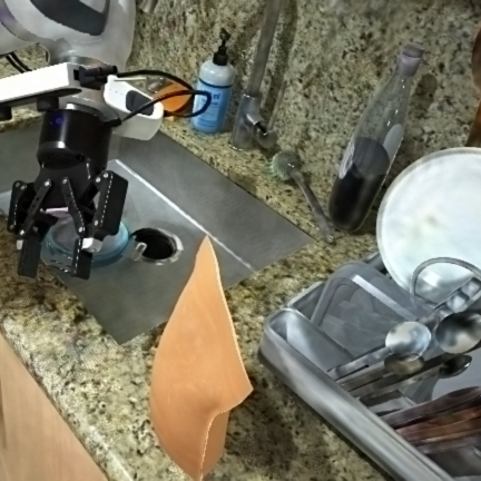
Operator: Does the bottle at pixel (360, 175) fit in 10 cm of space side to side? (Y/N)
Robot: Y
Operator: From this vantage point, how far off is the water faucet spout at pixel (264, 37)? Tell me briefly.
Robot: Looks like 89.6 cm.
Operator: What's the end-to-end length of the bottle at pixel (360, 175)? Tell me briefly.
Robot: around 23.8 cm
